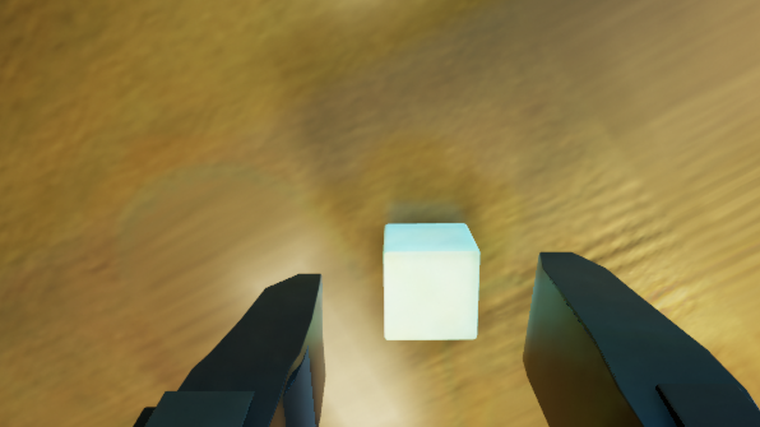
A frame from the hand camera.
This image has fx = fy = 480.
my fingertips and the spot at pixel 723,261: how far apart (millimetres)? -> roughly 94 mm
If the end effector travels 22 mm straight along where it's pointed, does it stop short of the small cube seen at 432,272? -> no
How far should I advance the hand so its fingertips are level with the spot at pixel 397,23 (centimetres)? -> roughly 4.5 cm
